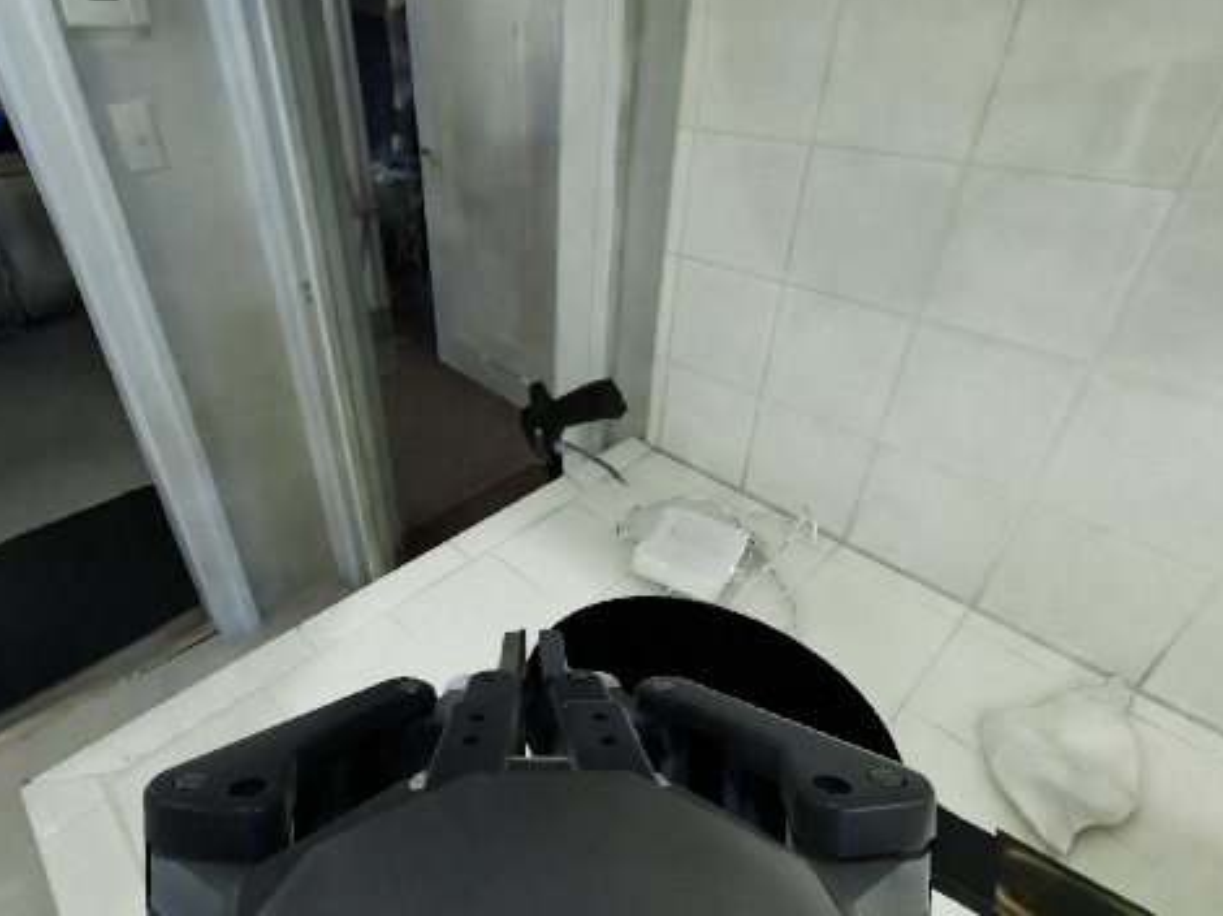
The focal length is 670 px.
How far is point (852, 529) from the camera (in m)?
0.620
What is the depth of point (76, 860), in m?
0.405
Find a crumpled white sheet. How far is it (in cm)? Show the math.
Location: (1073, 755)
Edges: (1048, 705), (1080, 827)
Size in pixels = √((1080 - 1048)² + (827 - 705)²) = 126 px
Real size ≈ 8.6 cm
Distance = focal length · real size / size in pixels = 670 · 8.6 / 126 = 45.7 cm
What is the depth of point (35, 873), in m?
1.261
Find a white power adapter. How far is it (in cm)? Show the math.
Location: (696, 565)
Edges: (645, 534), (733, 569)
Size in pixels = √((733 - 645)² + (569 - 534)²) = 95 px
Real size ≈ 7.9 cm
Distance = focal length · real size / size in pixels = 670 · 7.9 / 95 = 55.7 cm
